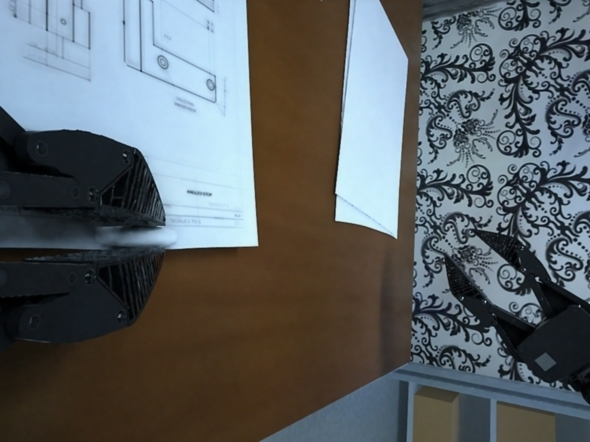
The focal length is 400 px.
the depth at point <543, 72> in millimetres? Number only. 690
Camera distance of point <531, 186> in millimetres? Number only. 674
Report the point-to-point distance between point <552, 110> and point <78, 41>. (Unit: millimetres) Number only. 738
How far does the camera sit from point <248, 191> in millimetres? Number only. 279
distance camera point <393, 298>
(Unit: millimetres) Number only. 600
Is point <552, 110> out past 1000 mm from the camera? No.
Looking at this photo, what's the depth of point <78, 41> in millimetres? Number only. 182
